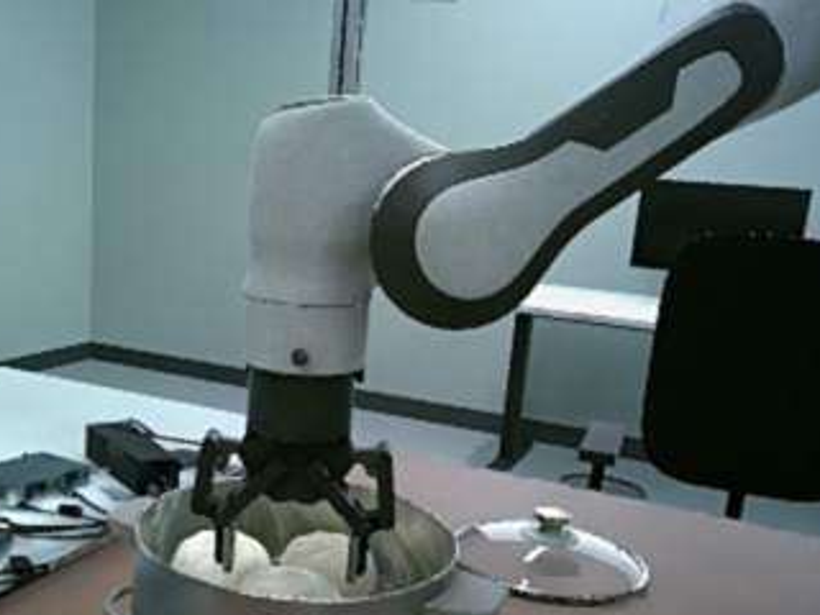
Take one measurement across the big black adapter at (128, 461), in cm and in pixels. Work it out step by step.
Actual size: about 8.3 cm
Edge pixels: (115, 479), (148, 435)
Apparent size = sqrt((148 - 115)^2 + (479 - 435)^2) = 55 px
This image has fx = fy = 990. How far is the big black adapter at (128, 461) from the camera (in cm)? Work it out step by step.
Distance from the camera = focal length * actual size / apparent size = 990 * 8.3 / 55 = 149.4 cm
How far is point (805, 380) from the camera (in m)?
2.102
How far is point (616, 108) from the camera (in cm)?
54.3
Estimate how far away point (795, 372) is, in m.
2.109
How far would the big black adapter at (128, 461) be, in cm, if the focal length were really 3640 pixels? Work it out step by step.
Distance from the camera = focal length * actual size / apparent size = 3640 * 8.3 / 55 = 549.3 cm
